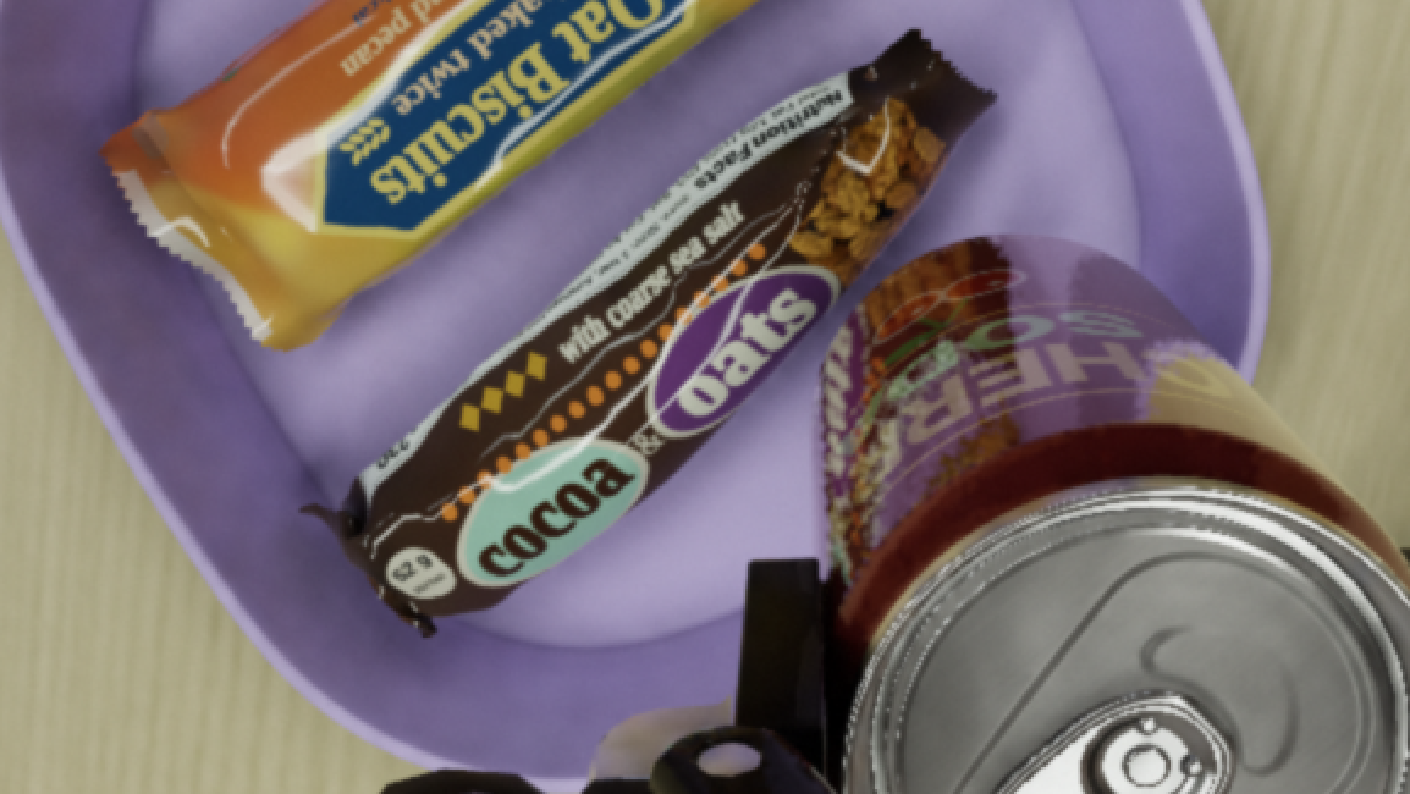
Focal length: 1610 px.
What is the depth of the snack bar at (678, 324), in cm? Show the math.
Actual span ≈ 12.6 cm
Edge pixels: (373, 590), (964, 76)
Span in pixels = √((964 - 373)² + (590 - 76)²) = 783 px
Depth = focal length · actual span / span in pixels = 1610 · 12.6 / 783 = 25.9 cm
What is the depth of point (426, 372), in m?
0.28
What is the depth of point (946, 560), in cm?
13.4
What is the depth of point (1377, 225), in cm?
28.0
